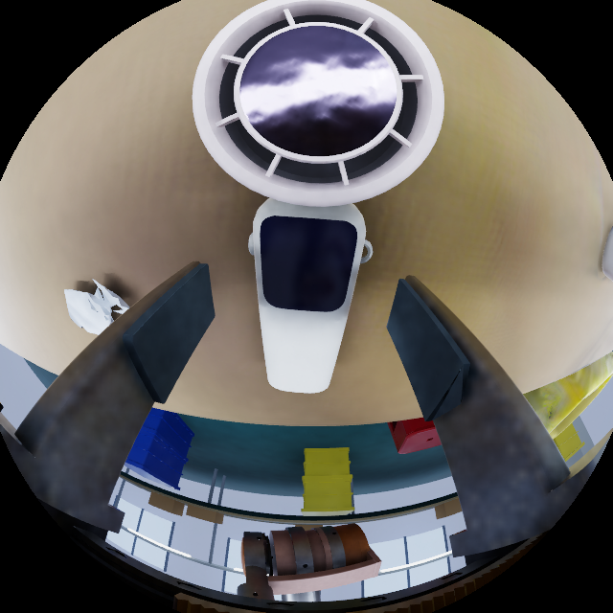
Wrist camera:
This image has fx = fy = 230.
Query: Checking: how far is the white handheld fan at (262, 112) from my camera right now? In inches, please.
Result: The depth of the white handheld fan at (262, 112) is 1.3 in.
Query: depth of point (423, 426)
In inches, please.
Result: In this image, the depth of point (423, 426) is roughly 28.5 in.
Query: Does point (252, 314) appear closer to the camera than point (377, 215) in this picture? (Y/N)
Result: N
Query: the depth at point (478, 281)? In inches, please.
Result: The distance from the camera to point (478, 281) is 4.4 in.
